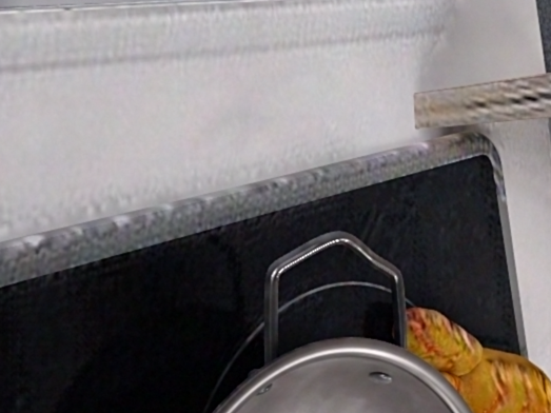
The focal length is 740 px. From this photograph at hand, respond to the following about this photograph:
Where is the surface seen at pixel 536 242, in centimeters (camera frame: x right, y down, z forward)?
(9.0, 1.2, 27.7)

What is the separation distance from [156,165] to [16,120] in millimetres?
36

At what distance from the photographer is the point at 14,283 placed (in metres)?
0.14

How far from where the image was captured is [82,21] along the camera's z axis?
0.16 m

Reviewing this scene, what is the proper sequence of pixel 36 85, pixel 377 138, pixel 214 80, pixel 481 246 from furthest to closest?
pixel 481 246 > pixel 377 138 > pixel 214 80 > pixel 36 85

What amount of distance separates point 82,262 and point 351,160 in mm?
88

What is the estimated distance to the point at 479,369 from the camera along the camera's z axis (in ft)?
0.74

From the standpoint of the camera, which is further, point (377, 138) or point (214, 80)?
point (377, 138)

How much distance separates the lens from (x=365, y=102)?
21.8 centimetres

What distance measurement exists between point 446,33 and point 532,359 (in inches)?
4.60

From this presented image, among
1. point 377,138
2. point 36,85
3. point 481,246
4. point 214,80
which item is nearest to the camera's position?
point 36,85

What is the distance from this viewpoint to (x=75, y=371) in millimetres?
154

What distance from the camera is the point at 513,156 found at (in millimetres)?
268

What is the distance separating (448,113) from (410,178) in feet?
0.07

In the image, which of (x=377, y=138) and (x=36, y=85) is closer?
(x=36, y=85)

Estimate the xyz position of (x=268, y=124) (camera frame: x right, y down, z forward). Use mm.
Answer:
(-2, -21, 194)

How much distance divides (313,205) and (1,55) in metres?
0.09

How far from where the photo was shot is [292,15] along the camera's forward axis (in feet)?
0.65

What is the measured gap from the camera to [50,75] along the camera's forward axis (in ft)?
0.50

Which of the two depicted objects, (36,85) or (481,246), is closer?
(36,85)

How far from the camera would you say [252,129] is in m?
0.19

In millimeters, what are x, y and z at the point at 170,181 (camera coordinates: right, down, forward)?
(-25, -6, 174)

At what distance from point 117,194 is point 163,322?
3.1cm
